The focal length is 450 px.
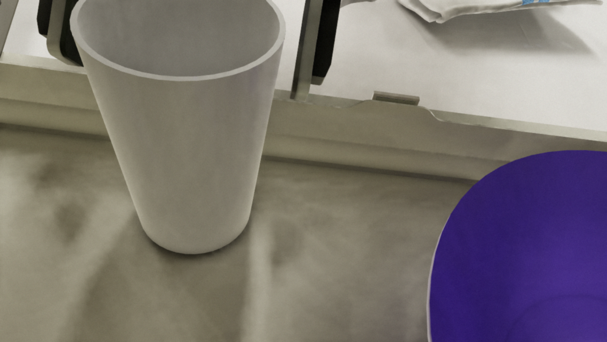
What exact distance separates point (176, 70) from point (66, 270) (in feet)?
0.314

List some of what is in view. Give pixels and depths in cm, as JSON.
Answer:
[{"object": "cup", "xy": [199, 131], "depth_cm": 14.0}]

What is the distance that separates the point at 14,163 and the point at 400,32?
289 millimetres

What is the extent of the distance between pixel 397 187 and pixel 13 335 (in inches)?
7.32

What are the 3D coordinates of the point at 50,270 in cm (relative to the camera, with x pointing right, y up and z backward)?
(-10.5, -4.1, -18.8)

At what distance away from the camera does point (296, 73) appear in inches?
6.44

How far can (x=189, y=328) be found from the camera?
0.591ft

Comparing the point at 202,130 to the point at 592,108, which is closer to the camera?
the point at 202,130

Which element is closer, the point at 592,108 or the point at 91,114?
the point at 91,114

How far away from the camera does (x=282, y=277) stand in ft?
0.661

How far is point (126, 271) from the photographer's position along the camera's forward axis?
0.632 feet

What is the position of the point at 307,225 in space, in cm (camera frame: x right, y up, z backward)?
(0.2, -2.7, -22.2)

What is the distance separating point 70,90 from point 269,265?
12.6 cm

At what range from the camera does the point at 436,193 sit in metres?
0.248

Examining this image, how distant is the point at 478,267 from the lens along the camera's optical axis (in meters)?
0.181

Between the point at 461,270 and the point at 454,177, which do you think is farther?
the point at 454,177

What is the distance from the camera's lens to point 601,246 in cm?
21.0

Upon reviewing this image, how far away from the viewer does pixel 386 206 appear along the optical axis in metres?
0.237
